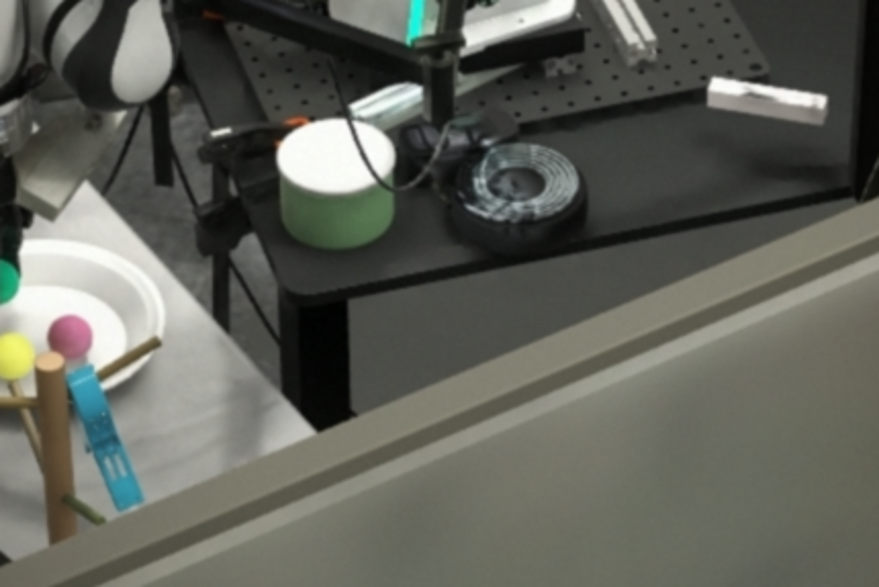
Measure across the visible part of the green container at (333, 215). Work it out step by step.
True size ≈ 9.7 cm
Endpoints: (282, 211), (392, 220)
Apparent size = √((392 − 282)² + (220 − 211)²) = 110 px
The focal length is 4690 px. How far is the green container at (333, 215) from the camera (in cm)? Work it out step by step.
Distance from the camera = focal length × true size ÷ apparent size = 4690 × 9.7 ÷ 110 = 413.6 cm
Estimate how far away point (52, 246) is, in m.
4.156
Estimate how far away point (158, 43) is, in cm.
386.9
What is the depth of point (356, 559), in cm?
268.3
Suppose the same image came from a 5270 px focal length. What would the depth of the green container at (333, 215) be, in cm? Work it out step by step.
Distance from the camera = focal length × true size ÷ apparent size = 5270 × 9.7 ÷ 110 = 464.7 cm
